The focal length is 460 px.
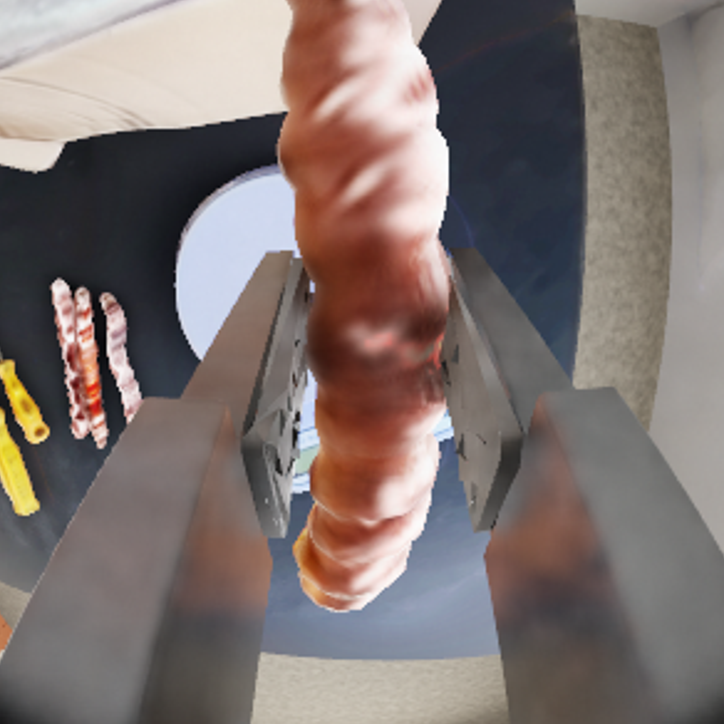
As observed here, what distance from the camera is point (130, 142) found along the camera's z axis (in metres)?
0.257

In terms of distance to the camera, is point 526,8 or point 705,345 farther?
point 705,345

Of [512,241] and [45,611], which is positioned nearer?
[45,611]

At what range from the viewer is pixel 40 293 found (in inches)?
11.58

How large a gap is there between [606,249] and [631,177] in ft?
0.644

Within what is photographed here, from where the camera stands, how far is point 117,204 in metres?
0.272

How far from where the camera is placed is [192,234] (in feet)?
0.793

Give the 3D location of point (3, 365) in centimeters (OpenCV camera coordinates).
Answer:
(-29.4, 1.3, 30.0)

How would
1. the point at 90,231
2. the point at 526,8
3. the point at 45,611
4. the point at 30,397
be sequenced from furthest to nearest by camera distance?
the point at 30,397 > the point at 90,231 > the point at 526,8 > the point at 45,611

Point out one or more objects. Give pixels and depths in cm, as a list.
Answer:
- long yellow screwdriver [3,442]: 32.2 cm
- pale copper twist [125,385]: 30.7 cm
- thick copper twist [365,370]: 5.8 cm

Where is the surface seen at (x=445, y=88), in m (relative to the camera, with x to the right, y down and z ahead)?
(0.054, -0.169, 0.248)

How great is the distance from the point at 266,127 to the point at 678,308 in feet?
3.852

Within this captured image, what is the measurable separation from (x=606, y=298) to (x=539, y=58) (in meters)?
0.958

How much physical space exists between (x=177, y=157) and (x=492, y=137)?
206 mm

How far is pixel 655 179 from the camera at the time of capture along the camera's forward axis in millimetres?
942

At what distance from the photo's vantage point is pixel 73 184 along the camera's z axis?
26.5 centimetres

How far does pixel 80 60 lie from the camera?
0.092 metres

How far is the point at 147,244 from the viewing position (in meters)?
0.283
